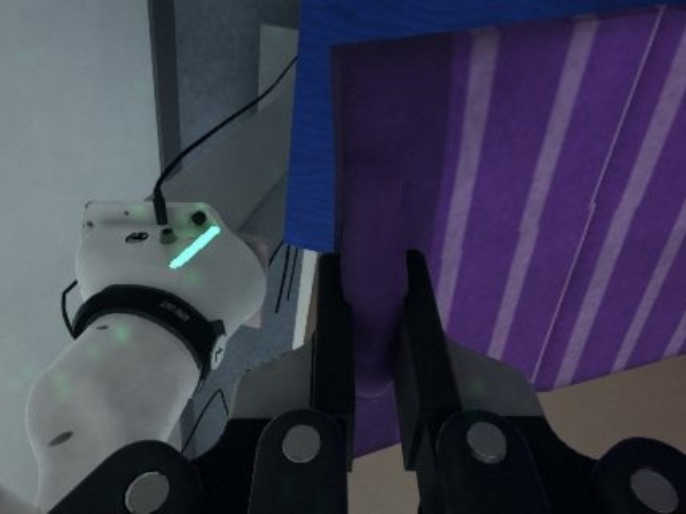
For this image, determine the depth of the spot at pixel <596, 305>. In cm, please. Format: JSON
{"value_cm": 15.8}
For this image, determine the depth of the spot at pixel <267, 121>. In cm, please. Format: JSON
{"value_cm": 86.8}
For this image, determine the depth of the spot at pixel <182, 68>. In cm, please. Format: JSON
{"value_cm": 107.7}
For this image, determine the depth of the spot at pixel <418, 461>. In cm, please. Format: JSON
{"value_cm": 7.5}
For this image, determine the depth of the spot at pixel <553, 121>. In cm, please. Format: JSON
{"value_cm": 11.0}
For this image, determine the depth of the spot at pixel <633, 57>. In cm, please. Format: JSON
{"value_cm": 11.0}
Would the spot at pixel <269, 355> be more than 300 cm from the camera in this shot? Format: JSON
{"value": false}
